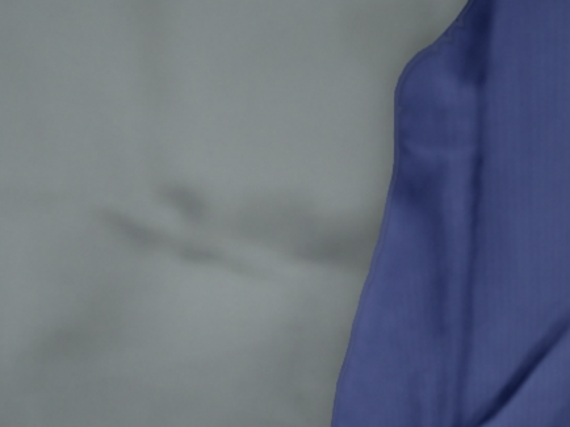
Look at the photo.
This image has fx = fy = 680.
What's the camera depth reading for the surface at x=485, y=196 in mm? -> 162 millimeters.
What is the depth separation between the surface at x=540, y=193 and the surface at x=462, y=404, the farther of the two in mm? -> It's 26 millimeters deeper.
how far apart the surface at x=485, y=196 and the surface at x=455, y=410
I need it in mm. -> roughly 65 millimeters
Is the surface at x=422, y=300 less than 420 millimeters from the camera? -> yes
